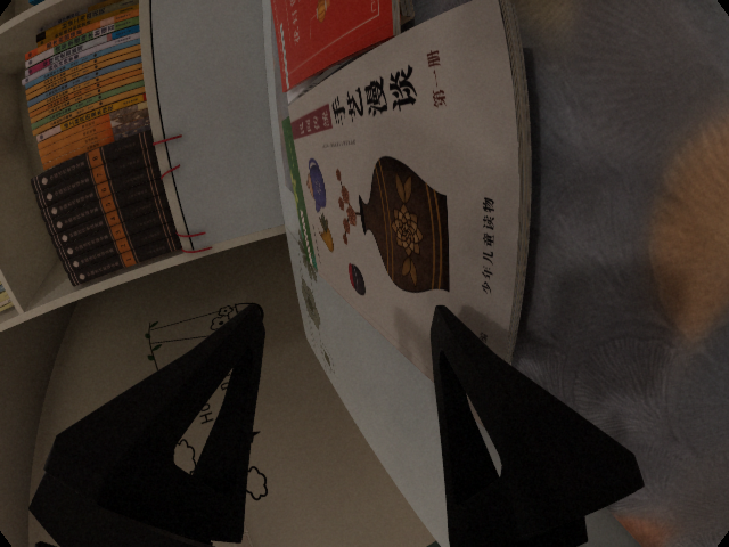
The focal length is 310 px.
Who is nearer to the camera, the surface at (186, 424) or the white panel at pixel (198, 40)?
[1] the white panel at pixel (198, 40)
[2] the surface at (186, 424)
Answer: [2]
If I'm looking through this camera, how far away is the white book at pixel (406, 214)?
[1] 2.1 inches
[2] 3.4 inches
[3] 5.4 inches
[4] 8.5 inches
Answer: [3]
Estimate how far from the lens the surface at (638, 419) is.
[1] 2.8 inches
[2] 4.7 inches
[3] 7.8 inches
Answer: [1]
